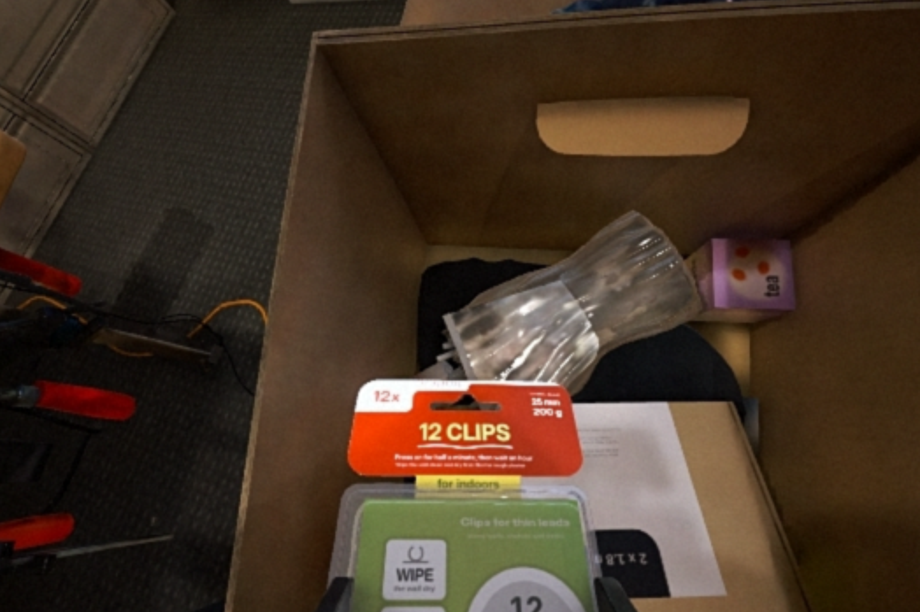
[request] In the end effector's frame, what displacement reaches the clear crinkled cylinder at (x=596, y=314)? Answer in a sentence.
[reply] The hand-frame displacement from the fingertips to the clear crinkled cylinder at (x=596, y=314) is 0.095 m to the right, 0.110 m up and 0.153 m forward.
